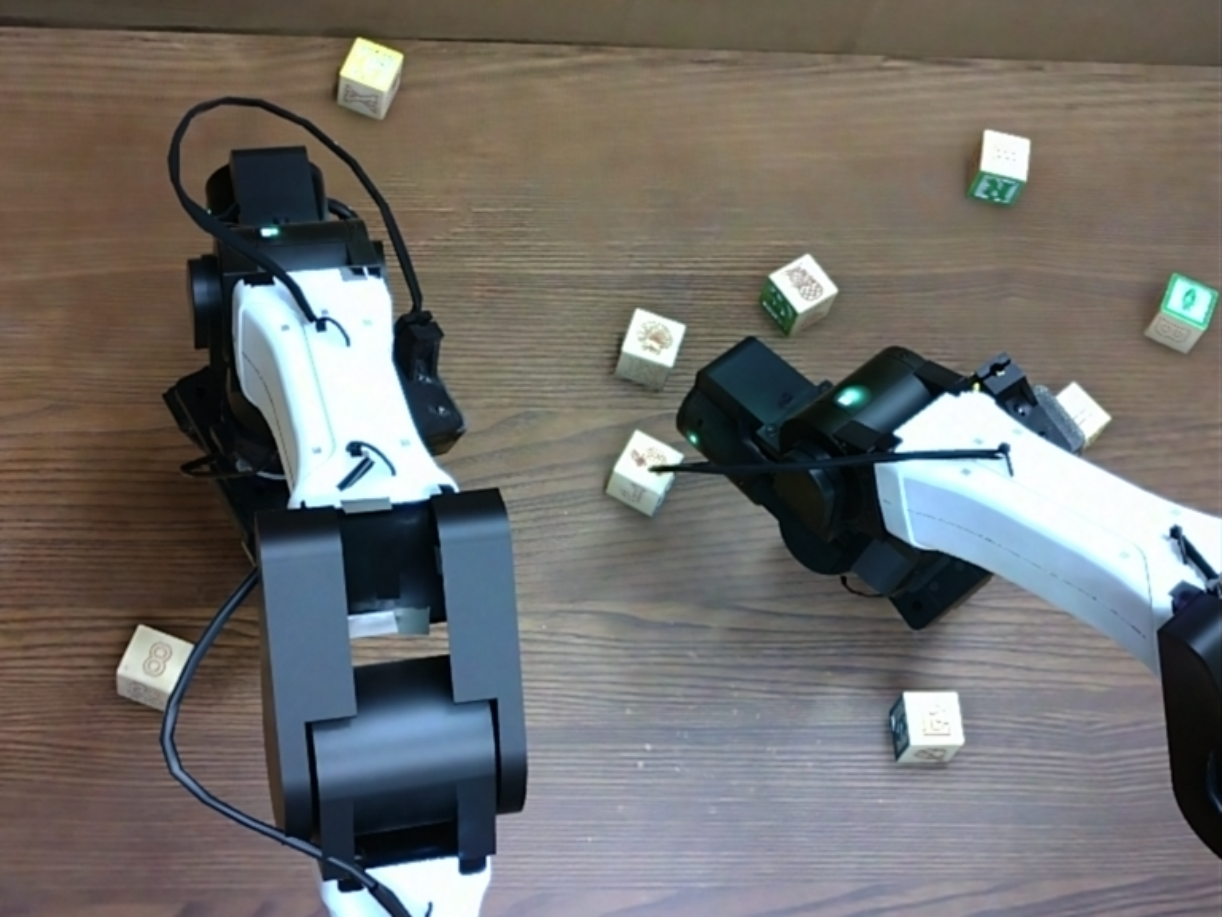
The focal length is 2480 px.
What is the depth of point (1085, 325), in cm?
149.7
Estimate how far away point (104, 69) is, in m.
1.46
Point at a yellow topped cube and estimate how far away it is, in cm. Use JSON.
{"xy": [373, 69], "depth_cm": 145.8}
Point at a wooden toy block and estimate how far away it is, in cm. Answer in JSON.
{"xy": [1179, 316], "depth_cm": 147.4}
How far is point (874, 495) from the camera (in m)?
1.13
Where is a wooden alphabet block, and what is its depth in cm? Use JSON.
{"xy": [926, 734], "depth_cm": 132.3}
